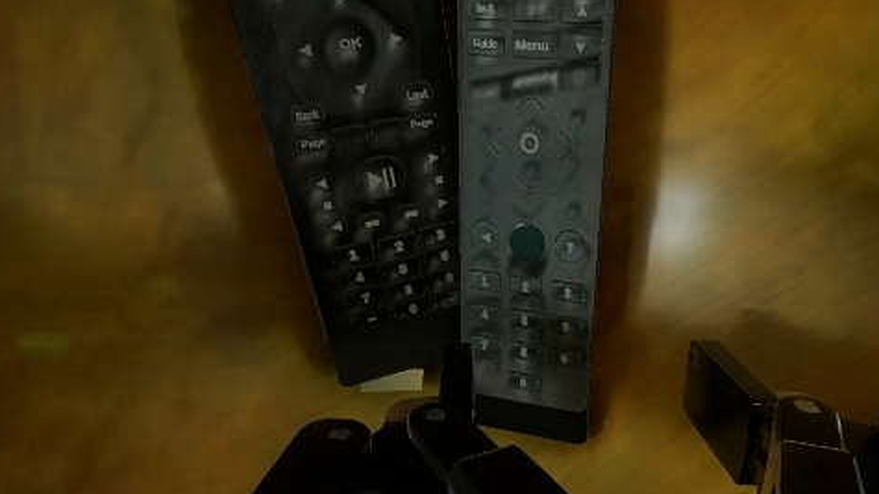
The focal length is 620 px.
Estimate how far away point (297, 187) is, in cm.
17.9
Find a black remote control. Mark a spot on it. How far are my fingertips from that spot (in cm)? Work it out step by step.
Where the fingertips would meet: at (578, 367), depth ≈ 17.3 cm
Black remote control: at (519, 291), depth ≈ 20.1 cm
Forward = object depth - fingertip depth = 20.1 - 17.3 = 2.8 cm
Right of the fingertips ≈ -1.5 cm
Down from the fingertips ≈ -2.3 cm
Total distance = sqrt(forward^2 + right^2 + down^2) = sqrt(2.8^2 + (-1.5)^2 + (-2.3)^2) = 3.9 cm
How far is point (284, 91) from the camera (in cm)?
16.8
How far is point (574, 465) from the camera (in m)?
0.222
